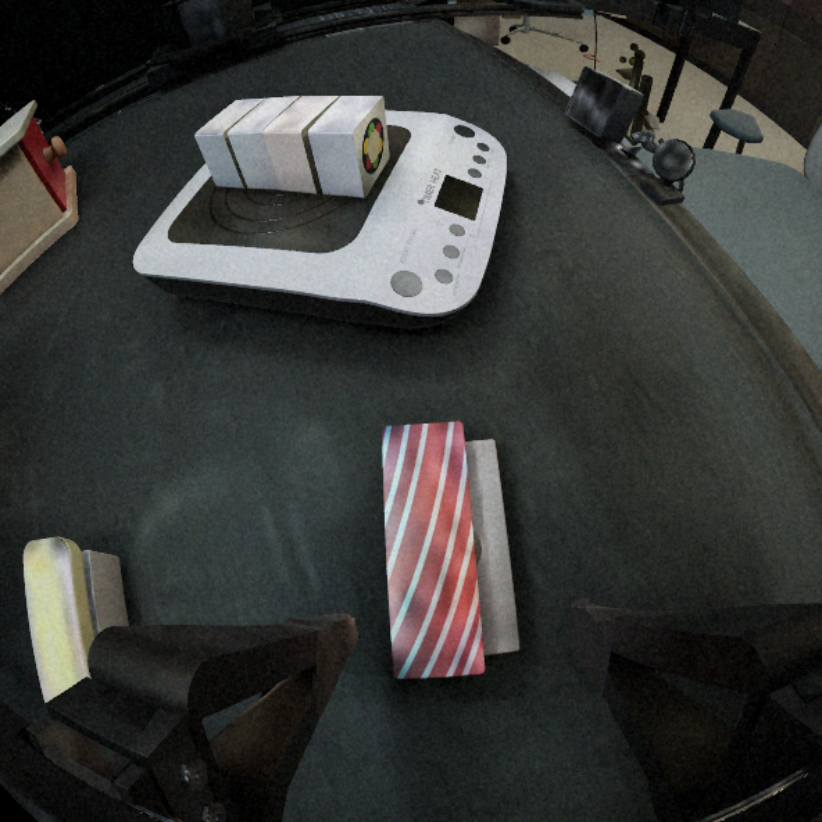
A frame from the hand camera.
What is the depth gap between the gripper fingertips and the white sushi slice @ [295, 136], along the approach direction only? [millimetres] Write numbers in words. Thirty-two millimetres.
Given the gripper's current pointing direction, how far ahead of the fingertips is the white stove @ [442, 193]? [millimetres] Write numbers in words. Sixty-nine millimetres.
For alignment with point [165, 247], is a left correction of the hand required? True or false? True.
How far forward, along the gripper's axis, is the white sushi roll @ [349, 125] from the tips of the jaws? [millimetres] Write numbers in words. Twenty-nine millimetres.
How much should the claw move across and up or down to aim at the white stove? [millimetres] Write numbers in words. Left by six millimetres, up by one hundred sixty-seven millimetres.
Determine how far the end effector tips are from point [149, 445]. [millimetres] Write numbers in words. One hundred fifty-eight millimetres.
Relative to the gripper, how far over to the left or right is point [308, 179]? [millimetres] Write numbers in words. Left by sixty-eight millimetres.
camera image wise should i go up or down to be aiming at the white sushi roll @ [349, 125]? Up.
